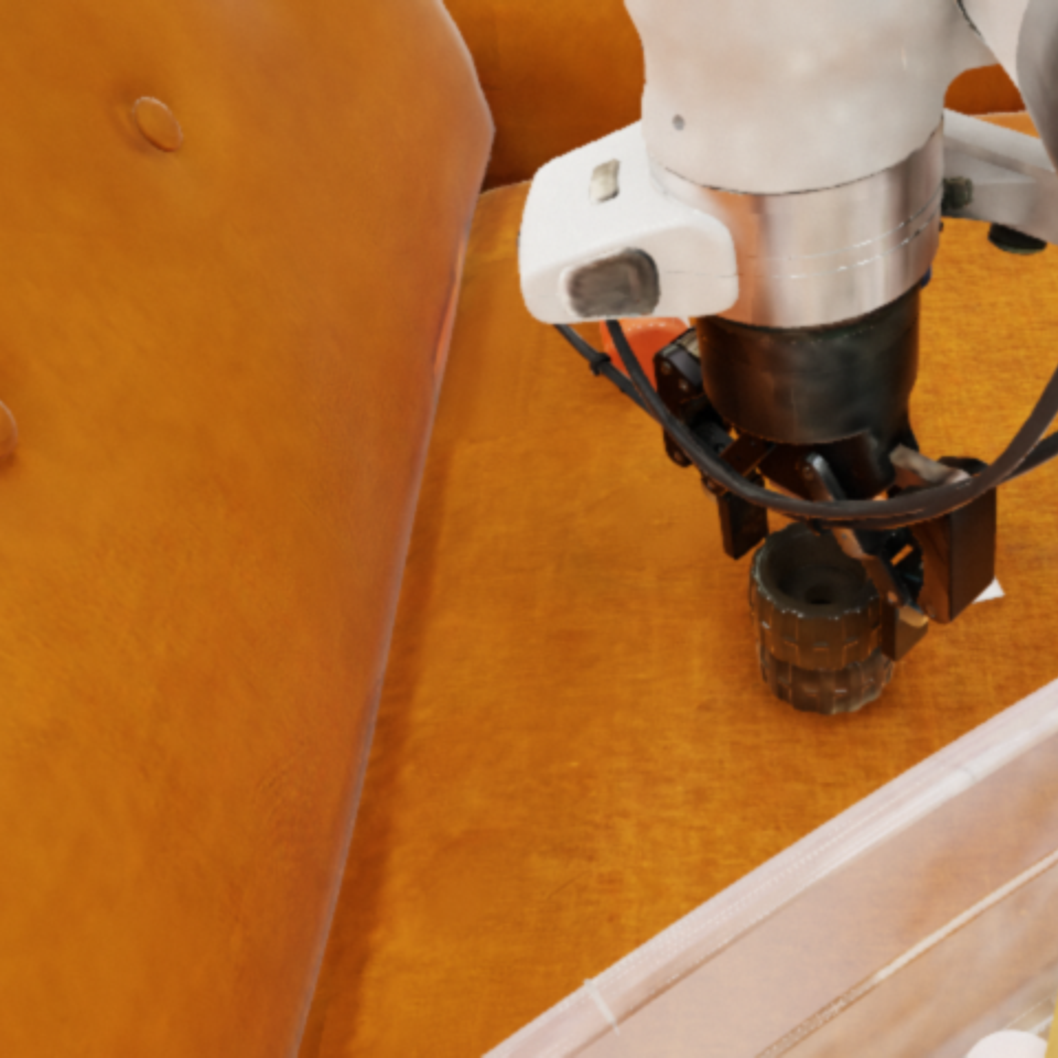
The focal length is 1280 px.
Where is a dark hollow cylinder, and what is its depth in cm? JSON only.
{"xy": [803, 693], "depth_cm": 53.9}
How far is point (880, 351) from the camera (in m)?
0.40
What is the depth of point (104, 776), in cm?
37.2
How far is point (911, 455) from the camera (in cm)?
43.8
